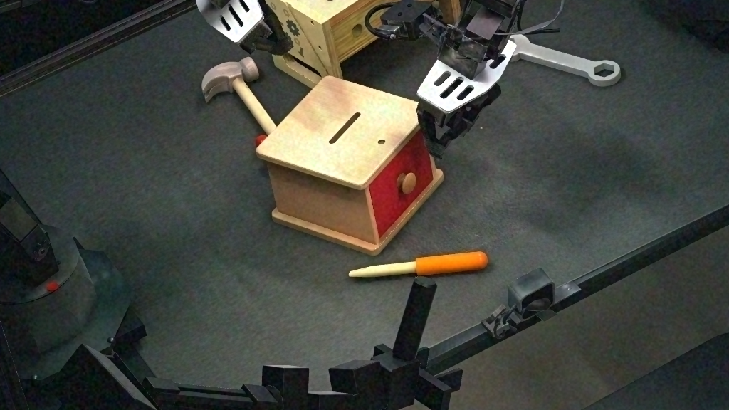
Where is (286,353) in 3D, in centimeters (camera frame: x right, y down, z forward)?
(-8.5, 16.1, 303.8)

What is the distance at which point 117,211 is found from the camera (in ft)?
10.699

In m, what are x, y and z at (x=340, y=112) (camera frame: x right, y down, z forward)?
(-0.027, -0.104, 3.161)

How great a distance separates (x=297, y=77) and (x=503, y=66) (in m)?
0.407

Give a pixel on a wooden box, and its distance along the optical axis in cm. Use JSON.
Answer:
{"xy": [347, 174], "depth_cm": 307.9}

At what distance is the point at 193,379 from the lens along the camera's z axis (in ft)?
9.941

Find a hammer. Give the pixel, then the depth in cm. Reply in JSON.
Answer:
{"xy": [223, 82], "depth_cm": 338.8}

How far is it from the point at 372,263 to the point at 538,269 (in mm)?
213

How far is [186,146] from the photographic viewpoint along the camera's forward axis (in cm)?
333.2

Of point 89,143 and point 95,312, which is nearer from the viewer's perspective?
point 95,312

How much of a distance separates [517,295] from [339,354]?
0.666 ft

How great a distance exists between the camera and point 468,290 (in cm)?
306.9

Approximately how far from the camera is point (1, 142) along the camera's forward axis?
11.127 feet

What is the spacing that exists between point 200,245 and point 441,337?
33.4cm

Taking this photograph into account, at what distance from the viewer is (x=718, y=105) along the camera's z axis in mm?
3240

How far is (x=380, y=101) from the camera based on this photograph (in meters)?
3.166

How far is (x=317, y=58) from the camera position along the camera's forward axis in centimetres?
332.0

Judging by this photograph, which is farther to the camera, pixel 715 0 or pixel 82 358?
pixel 715 0

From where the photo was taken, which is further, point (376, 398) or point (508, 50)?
point (508, 50)
